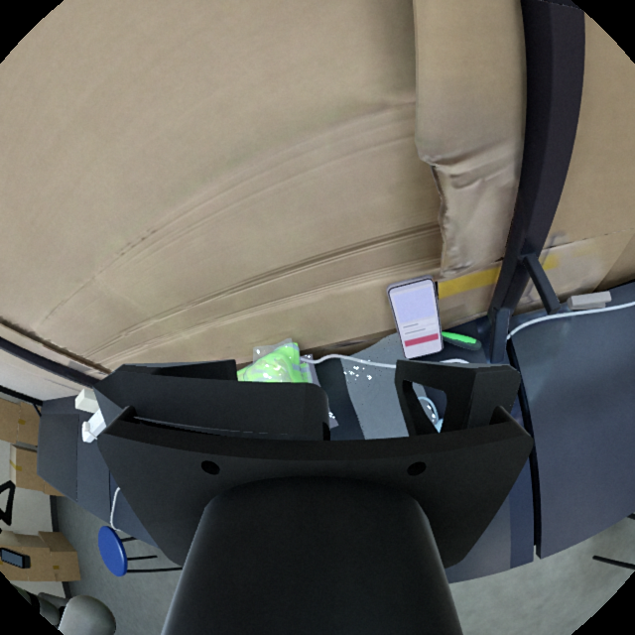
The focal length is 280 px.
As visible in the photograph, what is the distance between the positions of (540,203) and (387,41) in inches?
7.86

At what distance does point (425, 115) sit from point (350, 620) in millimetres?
225

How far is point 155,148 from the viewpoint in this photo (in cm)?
19.7

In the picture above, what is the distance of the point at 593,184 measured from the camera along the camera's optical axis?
195mm

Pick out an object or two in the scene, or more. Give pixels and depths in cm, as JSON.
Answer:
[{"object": "phone", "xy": [415, 303], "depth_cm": 41.7}, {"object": "small light grey block", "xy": [593, 298], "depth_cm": 35.2}, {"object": "brown cardboard sheet", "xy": [16, 337], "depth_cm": 42.3}]

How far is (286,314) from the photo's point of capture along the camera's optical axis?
487mm

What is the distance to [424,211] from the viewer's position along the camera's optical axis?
303 millimetres

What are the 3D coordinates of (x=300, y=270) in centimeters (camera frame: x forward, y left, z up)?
(39.3, 2.5, 6.7)

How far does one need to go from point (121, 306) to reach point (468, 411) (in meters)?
0.54

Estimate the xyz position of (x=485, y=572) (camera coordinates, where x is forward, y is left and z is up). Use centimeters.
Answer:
(27.2, -28.8, -43.8)

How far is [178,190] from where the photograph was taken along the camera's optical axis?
0.808 feet

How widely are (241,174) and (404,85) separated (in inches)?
6.78

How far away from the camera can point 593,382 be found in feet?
1.07

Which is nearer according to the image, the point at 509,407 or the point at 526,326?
the point at 509,407

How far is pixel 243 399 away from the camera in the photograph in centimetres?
6.5

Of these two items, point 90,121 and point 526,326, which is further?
point 526,326

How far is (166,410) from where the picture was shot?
6.2cm

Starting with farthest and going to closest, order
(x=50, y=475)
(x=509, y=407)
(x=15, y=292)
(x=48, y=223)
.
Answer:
(x=50, y=475) > (x=15, y=292) > (x=48, y=223) > (x=509, y=407)
